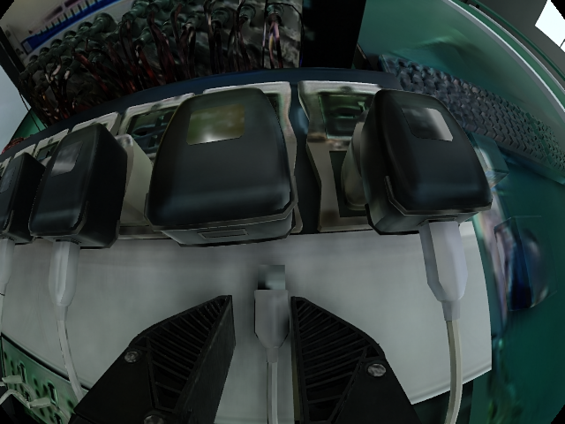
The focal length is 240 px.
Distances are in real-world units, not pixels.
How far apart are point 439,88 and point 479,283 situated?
0.249 metres

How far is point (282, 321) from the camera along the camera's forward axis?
8.9cm

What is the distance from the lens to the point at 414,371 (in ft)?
0.280

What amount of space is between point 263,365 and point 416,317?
77 millimetres

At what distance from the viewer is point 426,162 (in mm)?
60

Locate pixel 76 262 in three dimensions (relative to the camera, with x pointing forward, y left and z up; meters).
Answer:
(0.065, 0.080, -0.020)

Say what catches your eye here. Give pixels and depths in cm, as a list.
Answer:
- usb plug [272, 331]: 8.6 cm
- white usb cable [456, 359]: 4.8 cm
- black power adapter [71, 183]: 6.2 cm

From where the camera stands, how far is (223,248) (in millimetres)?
112

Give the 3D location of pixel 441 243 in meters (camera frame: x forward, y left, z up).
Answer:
(0.060, -0.048, -0.009)

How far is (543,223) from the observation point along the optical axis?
0.144 meters

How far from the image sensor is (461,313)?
0.094m

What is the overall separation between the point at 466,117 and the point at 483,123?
4.0 centimetres

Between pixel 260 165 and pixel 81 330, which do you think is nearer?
pixel 260 165

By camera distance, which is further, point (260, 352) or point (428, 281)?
point (260, 352)

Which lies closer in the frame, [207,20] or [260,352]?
[260,352]

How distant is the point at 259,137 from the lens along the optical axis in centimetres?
6.4

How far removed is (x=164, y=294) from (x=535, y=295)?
29.4 cm

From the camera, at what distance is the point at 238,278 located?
0.350ft
